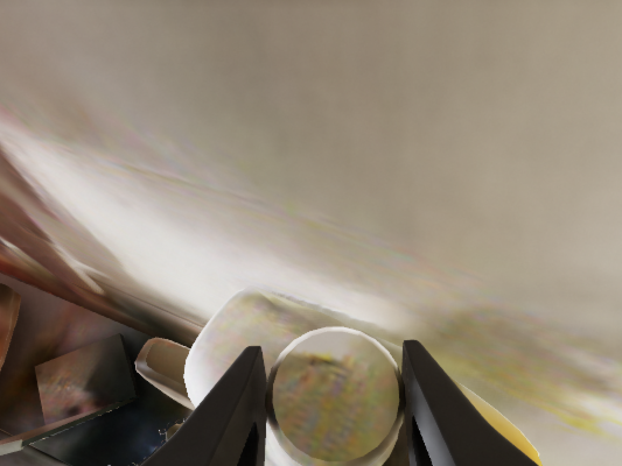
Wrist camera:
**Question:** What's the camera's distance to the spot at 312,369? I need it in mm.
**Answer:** 94 mm.

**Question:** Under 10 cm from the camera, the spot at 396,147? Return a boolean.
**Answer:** True

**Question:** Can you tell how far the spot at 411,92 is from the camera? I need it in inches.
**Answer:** 2.2 in.

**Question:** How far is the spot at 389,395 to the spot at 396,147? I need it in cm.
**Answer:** 4.9 cm.

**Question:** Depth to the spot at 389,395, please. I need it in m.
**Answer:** 0.092 m.

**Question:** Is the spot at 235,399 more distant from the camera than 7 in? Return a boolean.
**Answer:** False

